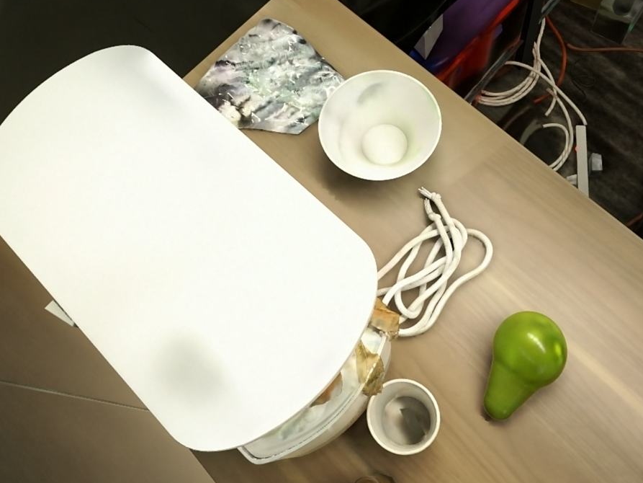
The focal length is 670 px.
the white appliance at x=187, y=232 z distance from camera ... 38 centimetres.
the white bowl at x=371, y=130 z-depth ... 72 centimetres.
closest to lens, the point at x=428, y=101 or the green toy fruit at x=519, y=339 ... The green toy fruit at x=519, y=339.
camera range to the light grey bar at x=582, y=183 ... 172 centimetres.
the point at x=30, y=107 compared to the point at x=581, y=66, nearer ... The point at x=30, y=107.
depth separation the point at x=393, y=391 to the point at x=597, y=186 ... 116 centimetres.
